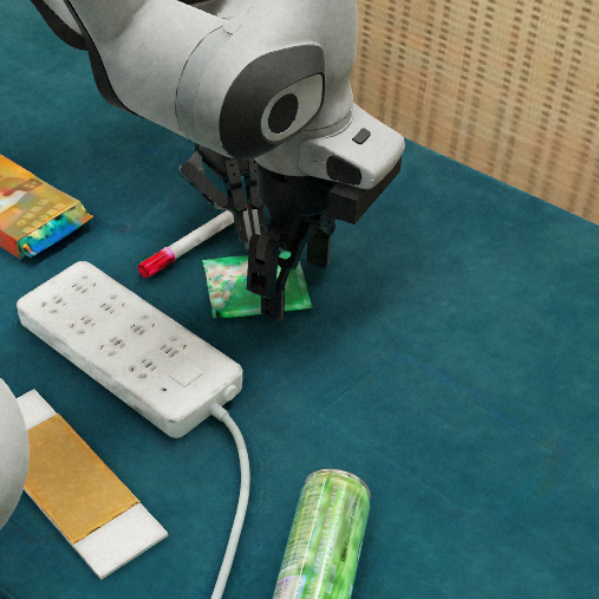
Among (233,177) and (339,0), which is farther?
(233,177)

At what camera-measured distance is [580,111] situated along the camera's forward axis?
1.58 meters

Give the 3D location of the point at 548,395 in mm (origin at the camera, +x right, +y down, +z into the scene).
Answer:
(223, 87, 1093)

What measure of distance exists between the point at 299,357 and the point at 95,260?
0.816ft

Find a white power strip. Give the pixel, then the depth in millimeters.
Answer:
(150, 359), 1072 millimeters

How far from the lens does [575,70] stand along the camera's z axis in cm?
155.6

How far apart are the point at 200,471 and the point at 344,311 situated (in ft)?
0.79

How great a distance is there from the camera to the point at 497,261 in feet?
4.02

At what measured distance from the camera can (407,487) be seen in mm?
1009

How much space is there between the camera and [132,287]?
3.885ft

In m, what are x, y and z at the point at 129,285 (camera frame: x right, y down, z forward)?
(-0.171, -0.014, 1.187)

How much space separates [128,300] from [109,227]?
151mm

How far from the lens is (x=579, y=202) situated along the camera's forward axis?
1662 mm

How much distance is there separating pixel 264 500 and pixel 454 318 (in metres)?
0.29

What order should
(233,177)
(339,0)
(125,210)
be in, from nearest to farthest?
(339,0)
(233,177)
(125,210)

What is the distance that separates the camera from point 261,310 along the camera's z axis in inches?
44.07

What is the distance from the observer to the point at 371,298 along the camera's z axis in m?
1.18
